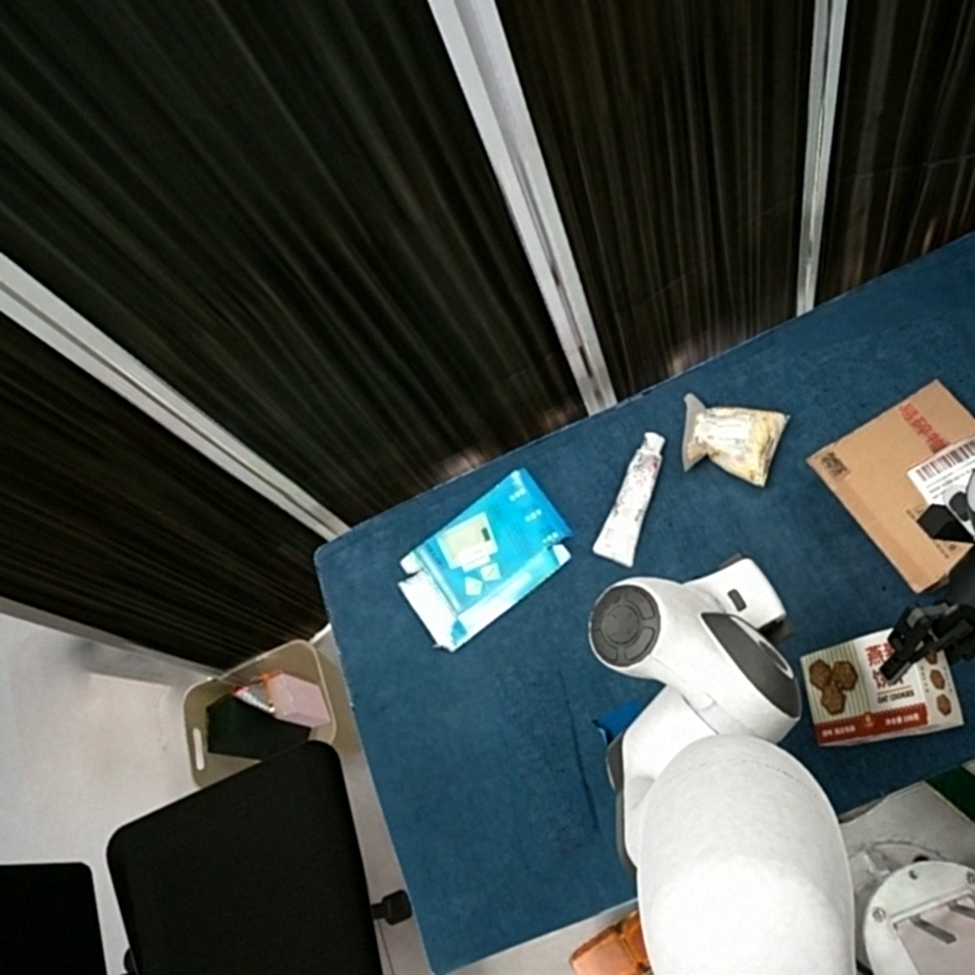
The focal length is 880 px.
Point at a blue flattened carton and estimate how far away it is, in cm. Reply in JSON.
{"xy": [455, 597], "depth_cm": 122.1}
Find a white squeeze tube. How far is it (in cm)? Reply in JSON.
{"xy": [613, 534], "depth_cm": 118.4}
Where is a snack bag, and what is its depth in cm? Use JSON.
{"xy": [734, 432], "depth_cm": 115.7}
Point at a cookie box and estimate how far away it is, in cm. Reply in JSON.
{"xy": [844, 715], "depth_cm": 94.8}
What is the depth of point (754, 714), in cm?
68.6
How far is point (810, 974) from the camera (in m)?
0.38
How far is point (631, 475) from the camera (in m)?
1.20
